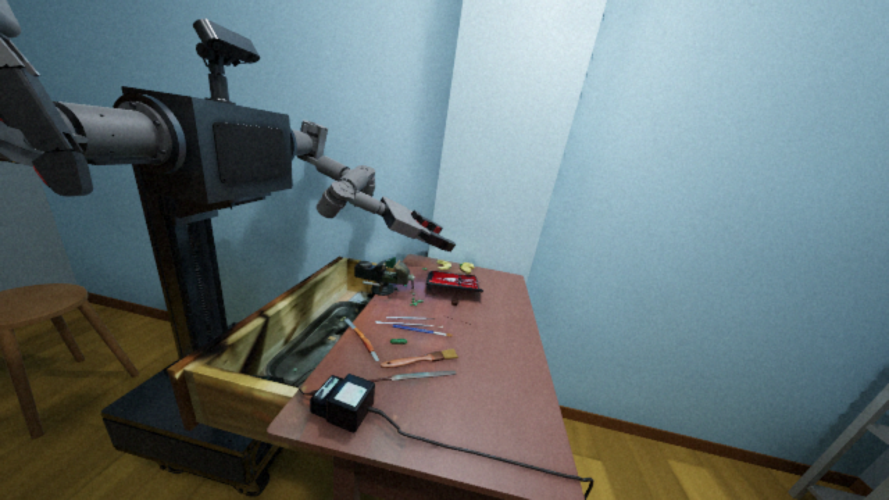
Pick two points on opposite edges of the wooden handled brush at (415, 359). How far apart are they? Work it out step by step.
True size: about 18.4 cm
Endpoints: (380, 366), (455, 353)
Apparent size = sqrt((455 - 380)^2 + (366 - 353)^2) = 76 px
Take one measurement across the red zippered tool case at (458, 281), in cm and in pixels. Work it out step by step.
True size: about 19.6 cm
Endpoints: (428, 277), (477, 284)
Apparent size = sqrt((477 - 428)^2 + (284 - 277)^2) = 49 px
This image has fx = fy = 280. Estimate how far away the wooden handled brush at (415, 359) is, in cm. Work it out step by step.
Distance = focal length * true size / apparent size = 280 * 18.4 / 76 = 67.8 cm
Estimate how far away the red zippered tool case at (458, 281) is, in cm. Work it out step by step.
Distance = focal length * true size / apparent size = 280 * 19.6 / 49 = 112.0 cm
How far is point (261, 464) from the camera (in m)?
0.969
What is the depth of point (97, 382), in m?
1.399
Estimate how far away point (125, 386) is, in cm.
140.0
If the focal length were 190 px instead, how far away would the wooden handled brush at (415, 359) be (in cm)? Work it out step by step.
Distance = focal length * true size / apparent size = 190 * 18.4 / 76 = 46.0 cm
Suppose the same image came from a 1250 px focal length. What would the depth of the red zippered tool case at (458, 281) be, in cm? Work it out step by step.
Distance = focal length * true size / apparent size = 1250 * 19.6 / 49 = 500.0 cm
